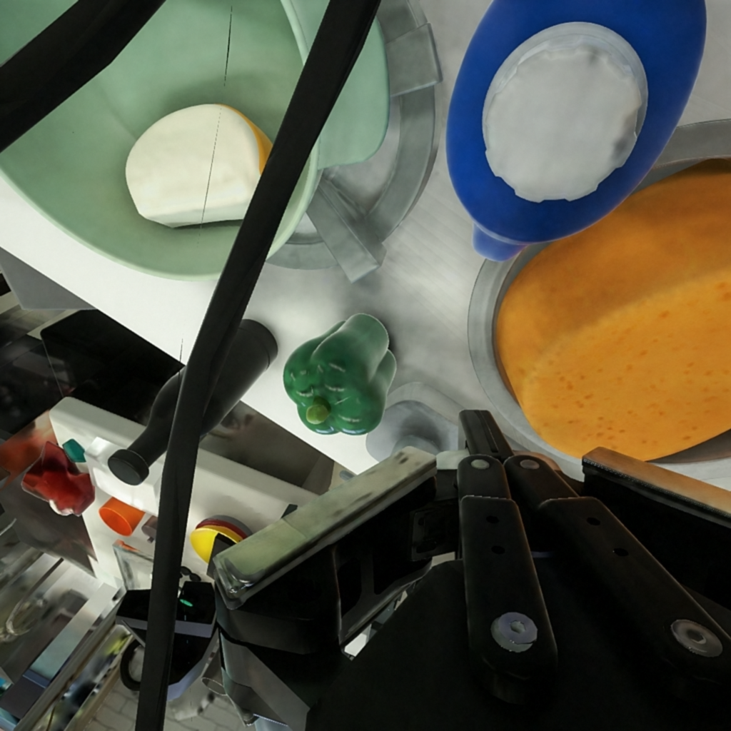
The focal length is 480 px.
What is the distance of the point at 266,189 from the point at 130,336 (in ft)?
4.65

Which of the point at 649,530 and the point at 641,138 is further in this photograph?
the point at 649,530

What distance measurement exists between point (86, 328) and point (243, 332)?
1276 mm

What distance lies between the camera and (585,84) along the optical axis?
61mm

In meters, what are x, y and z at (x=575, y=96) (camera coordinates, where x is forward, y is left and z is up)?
(0.062, -0.027, 0.035)

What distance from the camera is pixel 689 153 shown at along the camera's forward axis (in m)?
0.16

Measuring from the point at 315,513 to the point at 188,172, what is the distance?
0.420ft

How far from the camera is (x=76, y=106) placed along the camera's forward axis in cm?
17.6

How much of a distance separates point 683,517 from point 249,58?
182 millimetres

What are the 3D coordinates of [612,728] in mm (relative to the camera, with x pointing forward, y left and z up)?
(61, -32, -46)

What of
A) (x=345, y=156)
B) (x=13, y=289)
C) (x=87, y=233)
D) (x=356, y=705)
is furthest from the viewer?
(x=13, y=289)

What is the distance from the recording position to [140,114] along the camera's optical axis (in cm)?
18.2

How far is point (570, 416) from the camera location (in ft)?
0.67

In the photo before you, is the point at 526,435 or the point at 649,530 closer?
the point at 649,530

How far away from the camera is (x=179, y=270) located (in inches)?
6.87

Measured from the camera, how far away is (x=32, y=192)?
0.541ft

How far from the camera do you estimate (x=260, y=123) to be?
174mm
